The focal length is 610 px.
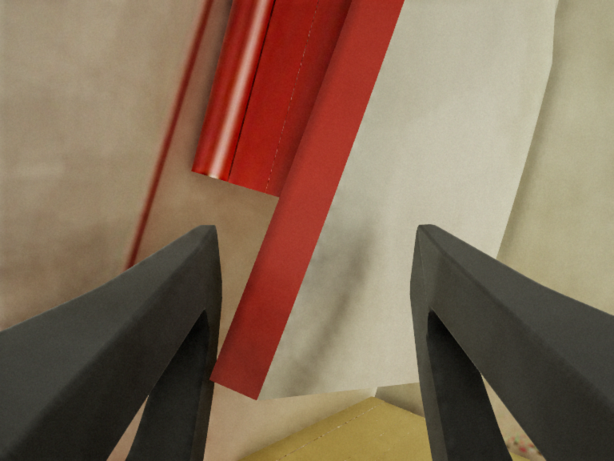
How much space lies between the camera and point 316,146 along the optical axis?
0.285ft

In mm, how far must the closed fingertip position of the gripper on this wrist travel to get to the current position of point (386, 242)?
18

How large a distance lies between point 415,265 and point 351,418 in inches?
7.01

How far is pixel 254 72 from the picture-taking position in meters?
0.12

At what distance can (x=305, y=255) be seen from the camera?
84mm

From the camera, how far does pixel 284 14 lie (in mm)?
116

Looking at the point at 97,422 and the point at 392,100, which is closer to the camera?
the point at 97,422

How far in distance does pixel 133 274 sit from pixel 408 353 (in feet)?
0.36

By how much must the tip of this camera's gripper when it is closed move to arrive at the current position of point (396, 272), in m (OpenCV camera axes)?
(0.017, 0.004, 0.026)

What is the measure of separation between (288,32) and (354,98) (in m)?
0.04

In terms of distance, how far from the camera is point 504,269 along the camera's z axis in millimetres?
71

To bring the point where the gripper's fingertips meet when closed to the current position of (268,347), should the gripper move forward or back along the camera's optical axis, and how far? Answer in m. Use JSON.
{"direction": "back", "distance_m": 0.019}

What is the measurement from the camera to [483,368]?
0.07 metres

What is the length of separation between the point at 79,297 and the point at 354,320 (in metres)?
0.06

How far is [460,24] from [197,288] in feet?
0.24

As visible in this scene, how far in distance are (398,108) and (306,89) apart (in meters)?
0.02

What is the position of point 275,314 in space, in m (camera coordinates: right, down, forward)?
(-0.004, 0.012, 0.083)

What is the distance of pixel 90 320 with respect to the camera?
55mm

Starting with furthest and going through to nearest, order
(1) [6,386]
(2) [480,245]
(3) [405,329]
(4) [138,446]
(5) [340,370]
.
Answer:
(2) [480,245] > (3) [405,329] > (5) [340,370] > (4) [138,446] > (1) [6,386]

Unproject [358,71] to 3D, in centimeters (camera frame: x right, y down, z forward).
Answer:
(0.7, -2.3, 8.7)

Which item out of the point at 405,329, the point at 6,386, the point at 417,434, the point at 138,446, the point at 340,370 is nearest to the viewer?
the point at 6,386

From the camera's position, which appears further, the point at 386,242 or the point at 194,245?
the point at 386,242

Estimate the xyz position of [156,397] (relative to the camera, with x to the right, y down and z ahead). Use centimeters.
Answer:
(-2.1, 2.3, 8.4)

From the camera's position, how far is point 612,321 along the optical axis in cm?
5.5

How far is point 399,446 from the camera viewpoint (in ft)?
0.80

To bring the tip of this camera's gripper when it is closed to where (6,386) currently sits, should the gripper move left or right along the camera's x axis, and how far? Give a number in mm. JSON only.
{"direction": "left", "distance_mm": 23}
